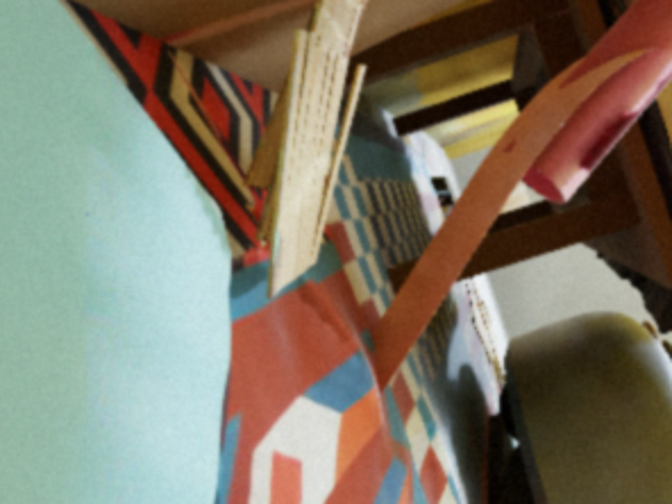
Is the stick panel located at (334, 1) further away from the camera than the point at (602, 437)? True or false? false
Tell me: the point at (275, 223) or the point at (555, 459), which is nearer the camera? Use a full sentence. Looking at the point at (275, 223) and the point at (555, 459), what sits nearer the lens is the point at (275, 223).
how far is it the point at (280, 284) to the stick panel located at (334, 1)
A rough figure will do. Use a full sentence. The actual distance between the point at (280, 284) and the stick panel located at (334, 1) is close to 13 cm.
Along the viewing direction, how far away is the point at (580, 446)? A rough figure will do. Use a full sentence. The z-distance from the camera to the point at (580, 446) is 75 cm.
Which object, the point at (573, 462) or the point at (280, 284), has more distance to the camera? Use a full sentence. From the camera's viewpoint, the farther of the point at (573, 462) and the point at (280, 284) is the point at (573, 462).
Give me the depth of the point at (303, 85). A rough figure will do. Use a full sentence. The camera sees the point at (303, 85) at a depth of 30 cm.
